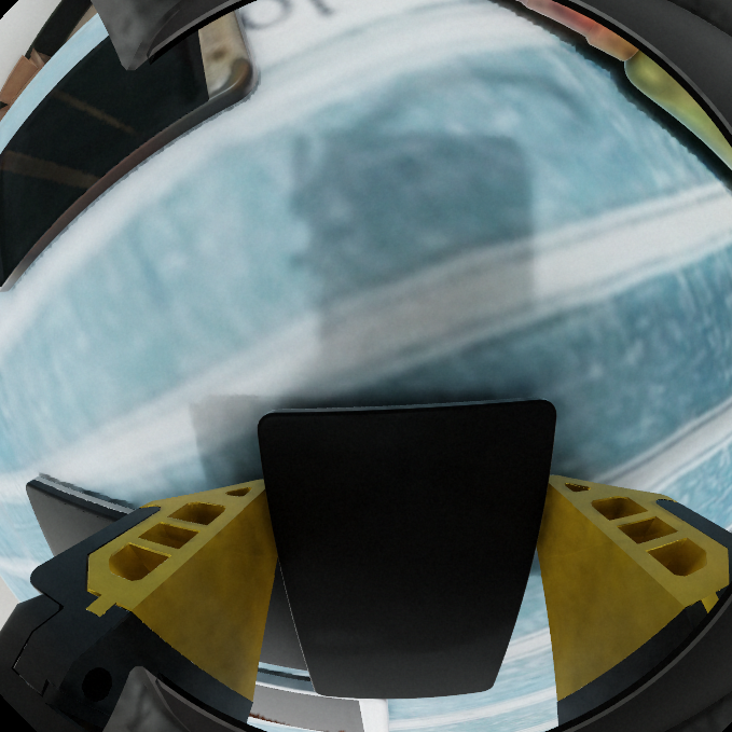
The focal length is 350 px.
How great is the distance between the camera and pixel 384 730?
12.7cm

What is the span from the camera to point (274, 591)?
97 millimetres

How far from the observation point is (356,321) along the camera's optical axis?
8.7 centimetres

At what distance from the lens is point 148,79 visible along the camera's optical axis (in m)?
0.068

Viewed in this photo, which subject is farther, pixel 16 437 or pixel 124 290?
pixel 16 437

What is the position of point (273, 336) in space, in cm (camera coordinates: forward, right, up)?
(9.0, -2.4, 0.8)

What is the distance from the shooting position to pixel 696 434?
0.271ft

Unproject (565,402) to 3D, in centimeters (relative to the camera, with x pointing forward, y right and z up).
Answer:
(8.6, 5.5, -1.0)

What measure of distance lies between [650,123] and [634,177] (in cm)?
2.4

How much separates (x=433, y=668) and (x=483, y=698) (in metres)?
0.088

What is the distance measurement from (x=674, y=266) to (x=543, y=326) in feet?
0.167

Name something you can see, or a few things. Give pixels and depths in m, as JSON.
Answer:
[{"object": "gold smartphone", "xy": [38, 161], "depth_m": 0.077}, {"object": "black slab", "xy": [391, 574], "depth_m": 0.086}]

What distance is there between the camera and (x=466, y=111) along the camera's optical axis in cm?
7.1

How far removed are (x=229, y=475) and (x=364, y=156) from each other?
10.0cm

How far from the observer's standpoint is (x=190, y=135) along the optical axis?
79 millimetres

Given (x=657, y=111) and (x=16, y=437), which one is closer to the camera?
(x=657, y=111)

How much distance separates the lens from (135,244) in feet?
0.289

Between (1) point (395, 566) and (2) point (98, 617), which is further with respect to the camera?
(1) point (395, 566)
